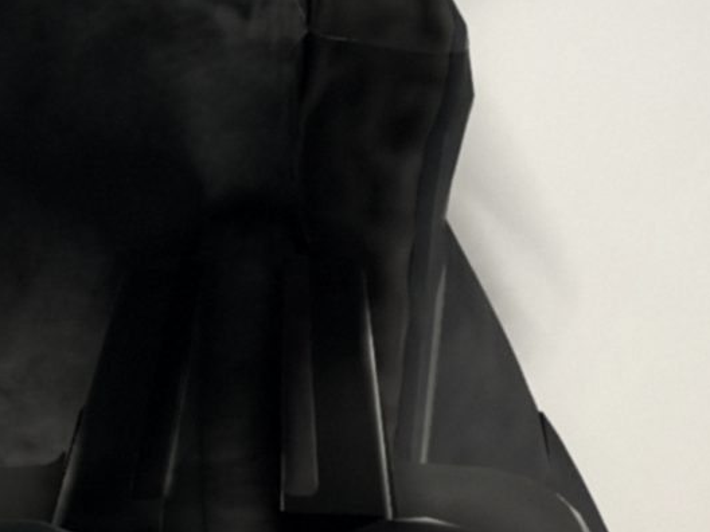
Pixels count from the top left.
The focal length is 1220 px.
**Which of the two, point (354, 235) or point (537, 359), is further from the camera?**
point (537, 359)

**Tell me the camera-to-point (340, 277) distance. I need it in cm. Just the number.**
9.7

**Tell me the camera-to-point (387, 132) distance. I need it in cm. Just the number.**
10.3

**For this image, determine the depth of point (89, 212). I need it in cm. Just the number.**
10.3

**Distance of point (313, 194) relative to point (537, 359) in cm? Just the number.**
11.3

